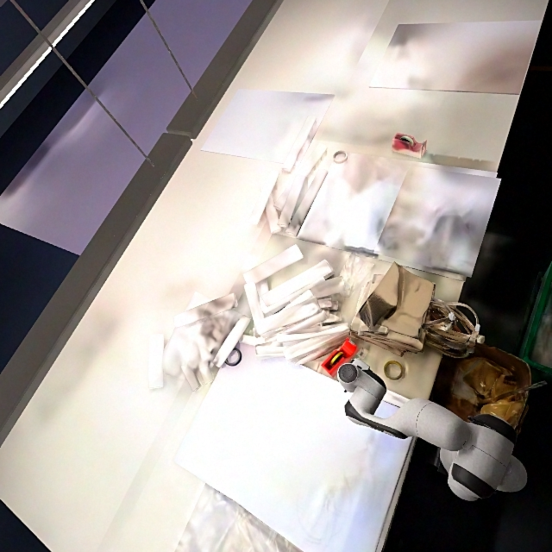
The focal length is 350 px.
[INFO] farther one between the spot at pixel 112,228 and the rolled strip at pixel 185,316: the rolled strip at pixel 185,316
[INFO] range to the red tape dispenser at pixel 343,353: 1.8 m
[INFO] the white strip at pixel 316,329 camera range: 1.8 m
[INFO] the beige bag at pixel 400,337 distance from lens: 1.6 m
